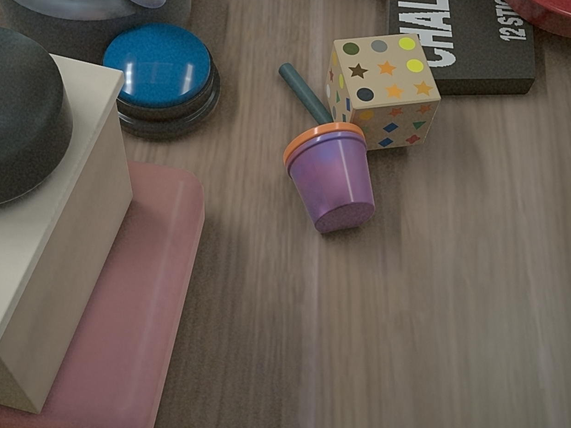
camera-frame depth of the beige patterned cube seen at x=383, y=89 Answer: It's roughly 0.510 m from the lens.
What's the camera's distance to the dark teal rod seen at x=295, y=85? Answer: Roughly 0.580 m.
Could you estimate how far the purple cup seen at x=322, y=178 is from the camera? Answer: About 0.495 m from the camera.
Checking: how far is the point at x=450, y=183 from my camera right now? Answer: Depth: 0.558 m.
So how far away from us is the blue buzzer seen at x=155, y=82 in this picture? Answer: The blue buzzer seen at x=155, y=82 sits about 0.531 m away.
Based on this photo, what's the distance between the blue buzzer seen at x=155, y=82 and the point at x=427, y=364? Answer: Estimated: 0.267 m.
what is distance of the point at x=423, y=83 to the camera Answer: The point at x=423, y=83 sits about 0.516 m away.
